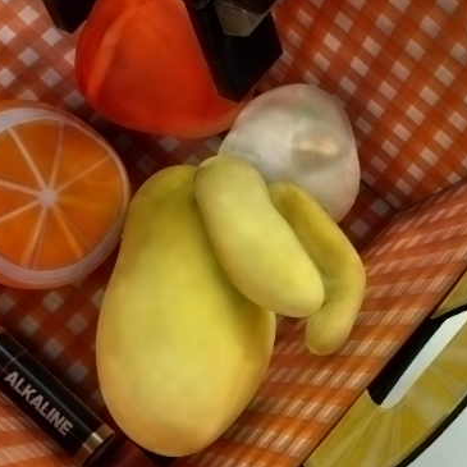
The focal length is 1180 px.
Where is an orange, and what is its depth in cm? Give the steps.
Pixel: (51, 193)
Endpoints: (10, 286), (56, 107)
Size in pixels = sqrt((56 - 10)^2 + (286 - 107)^2) = 185 px
Actual size ≈ 5.3 cm
Distance from the camera = focal length * actual size / size in pixels = 1180 * 5.3 / 185 = 33.8 cm
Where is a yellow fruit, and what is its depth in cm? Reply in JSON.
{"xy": [165, 387], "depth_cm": 29.1}
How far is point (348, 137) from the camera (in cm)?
33.8
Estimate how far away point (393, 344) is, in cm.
28.2
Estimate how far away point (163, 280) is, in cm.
29.9
